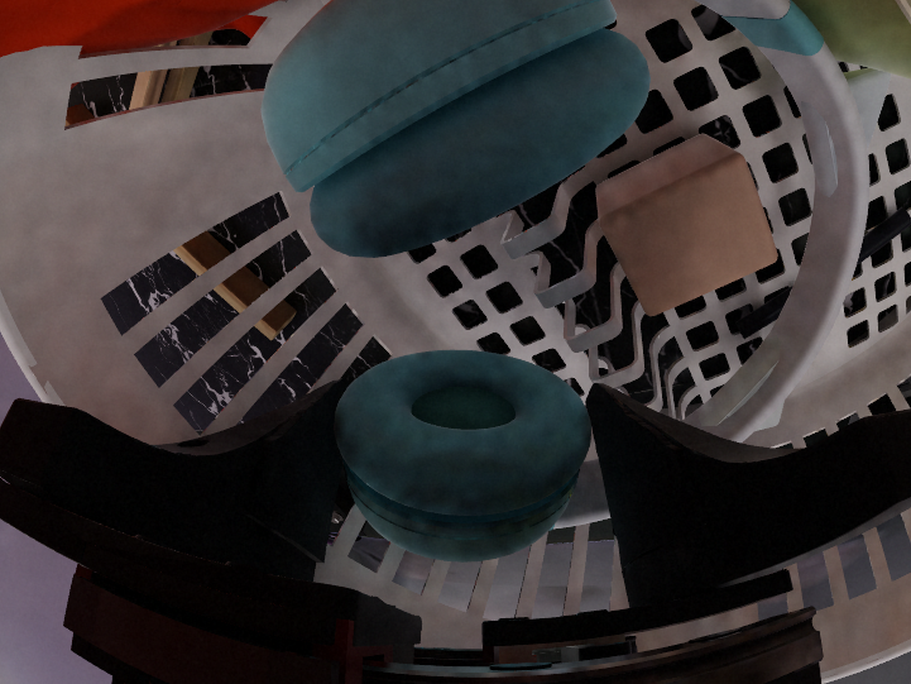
**Question:** Nearer to the end effector: the black pen at <876, 234> or the pinkish-tan block?
**Answer:** The pinkish-tan block.

